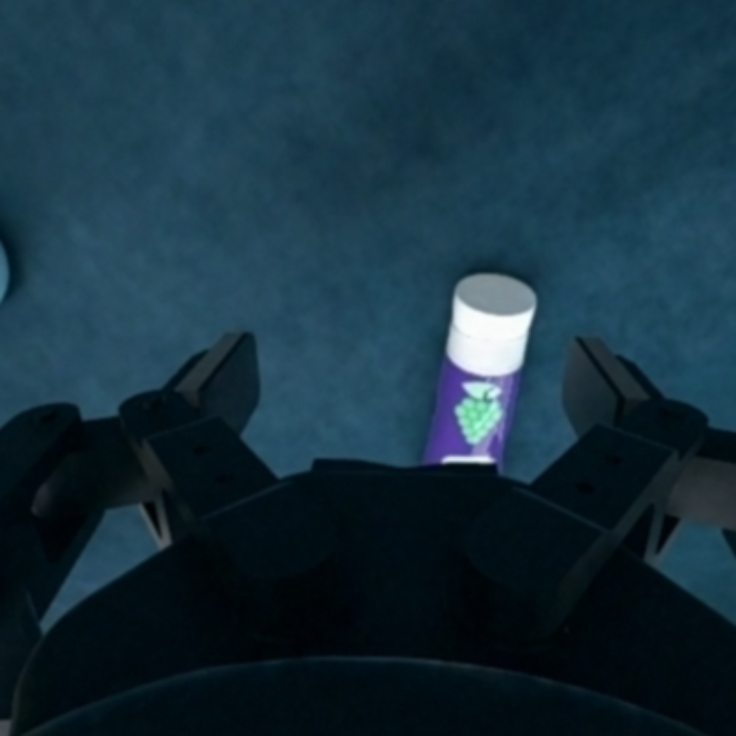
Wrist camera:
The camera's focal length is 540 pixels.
Depth reading at the spot at pixel (712, 550)?
=> The estimated depth of the spot at pixel (712, 550) from the camera is 32.8 cm.
how far between the toothpaste tube at pixel (468, 392) and the spot at pixel (712, 550)
=> The distance separating the toothpaste tube at pixel (468, 392) and the spot at pixel (712, 550) is roughly 21.9 cm.
which is nearer, the spot at pixel (473, 264) or the spot at pixel (102, 487)
=> The nearer to the camera, of the spot at pixel (473, 264) and the spot at pixel (102, 487), is the spot at pixel (102, 487).
Which has the lower depth value, the spot at pixel (313, 53) or the toothpaste tube at pixel (468, 392)?
=> Of the toothpaste tube at pixel (468, 392) and the spot at pixel (313, 53), the one nearer the lens is the spot at pixel (313, 53).
What is the true 3D distance from the spot at pixel (615, 313) to the spot at pixel (151, 108)?
=> Going straight from the spot at pixel (615, 313) to the spot at pixel (151, 108) covers 21.1 cm.
Estimate the distance from the camera to the spot at pixel (151, 108).
=> In this image, the depth of the spot at pixel (151, 108) is roughly 20.2 cm.
what is distance between the spot at pixel (313, 53) and the spot at pixel (620, 373)
=> The straight-line distance between the spot at pixel (313, 53) and the spot at pixel (620, 373) is 15.3 cm.
